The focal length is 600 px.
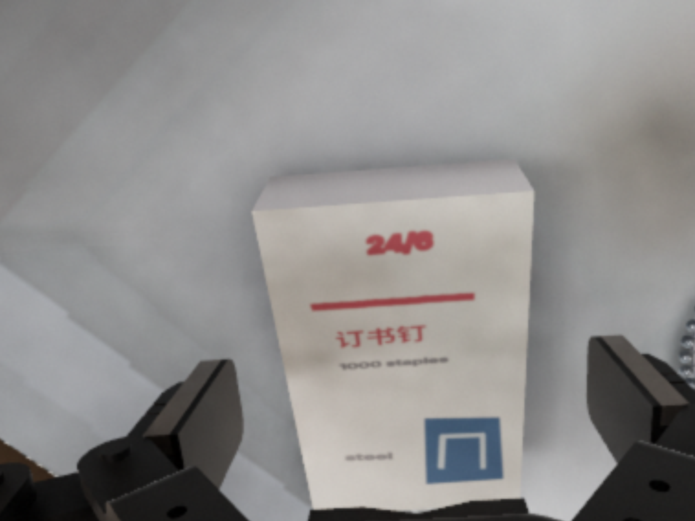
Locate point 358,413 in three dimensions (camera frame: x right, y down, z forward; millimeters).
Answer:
(4, 45, 174)

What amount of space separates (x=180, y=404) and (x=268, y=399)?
0.08 meters

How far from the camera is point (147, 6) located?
0.14 m

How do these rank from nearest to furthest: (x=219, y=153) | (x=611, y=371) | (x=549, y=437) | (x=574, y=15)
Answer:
(x=611, y=371) < (x=574, y=15) < (x=219, y=153) < (x=549, y=437)

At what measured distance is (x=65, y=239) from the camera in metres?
0.18

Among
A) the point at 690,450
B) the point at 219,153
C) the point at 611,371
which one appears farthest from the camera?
the point at 219,153

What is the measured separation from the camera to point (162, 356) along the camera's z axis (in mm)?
191

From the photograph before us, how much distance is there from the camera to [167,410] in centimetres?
12.0

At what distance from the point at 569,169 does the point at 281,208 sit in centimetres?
8.1

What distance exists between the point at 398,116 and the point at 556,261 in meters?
0.07

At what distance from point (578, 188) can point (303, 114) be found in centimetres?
8.0

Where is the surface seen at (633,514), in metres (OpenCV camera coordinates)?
(0.034, 0.030, 0.067)

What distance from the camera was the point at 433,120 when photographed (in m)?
0.16

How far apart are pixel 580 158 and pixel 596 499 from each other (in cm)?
11.4

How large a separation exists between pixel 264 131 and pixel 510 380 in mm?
98

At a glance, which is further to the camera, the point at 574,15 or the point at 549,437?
the point at 549,437

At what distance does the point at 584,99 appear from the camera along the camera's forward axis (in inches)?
6.11

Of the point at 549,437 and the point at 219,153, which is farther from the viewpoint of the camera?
the point at 549,437

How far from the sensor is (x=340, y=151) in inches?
6.53

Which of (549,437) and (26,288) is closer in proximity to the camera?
(26,288)

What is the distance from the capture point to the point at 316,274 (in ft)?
0.51

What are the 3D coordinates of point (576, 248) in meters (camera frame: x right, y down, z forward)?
(0.069, -0.004, 0.174)

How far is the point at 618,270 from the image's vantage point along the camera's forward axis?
17.7cm
